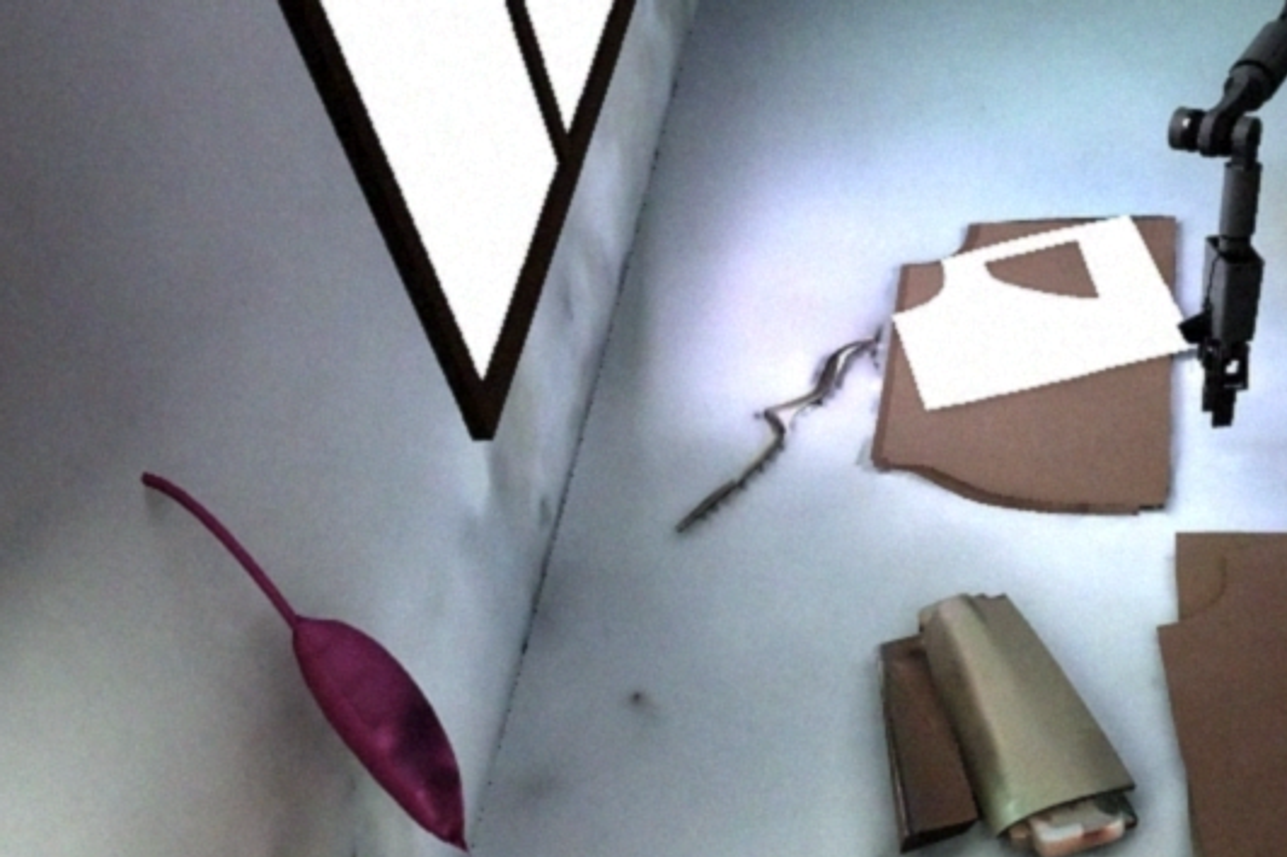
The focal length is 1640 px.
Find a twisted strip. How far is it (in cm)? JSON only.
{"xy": [772, 441], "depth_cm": 222.0}
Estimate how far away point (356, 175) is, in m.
1.631
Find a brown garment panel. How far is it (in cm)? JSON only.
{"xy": [1198, 587], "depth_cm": 193.3}
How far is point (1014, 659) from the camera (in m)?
1.852
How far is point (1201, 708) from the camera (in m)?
1.825
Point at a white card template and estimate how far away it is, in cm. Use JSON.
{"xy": [1065, 342], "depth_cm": 223.8}
